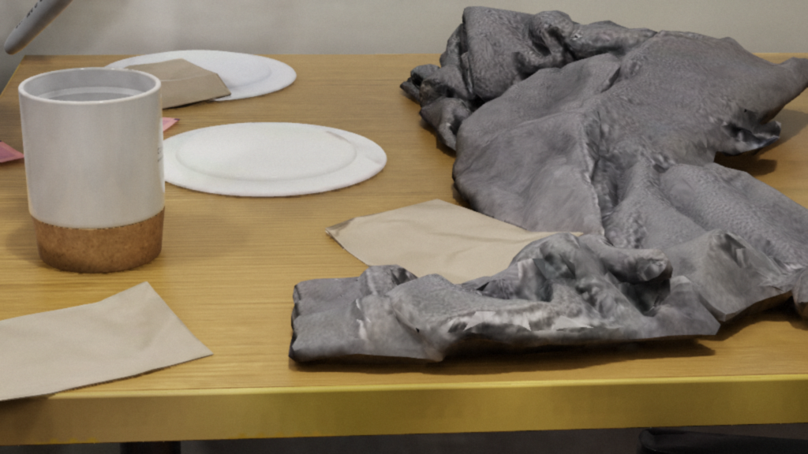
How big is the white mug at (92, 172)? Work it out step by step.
Actual span ≈ 14.1 cm
Opposite edges: (89, 67), (96, 273)
Span in the image = sqrt((96 - 89)^2 + (273 - 67)^2) = 206 px
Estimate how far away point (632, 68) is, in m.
1.144
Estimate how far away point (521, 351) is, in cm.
81.8
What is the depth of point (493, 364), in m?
0.816
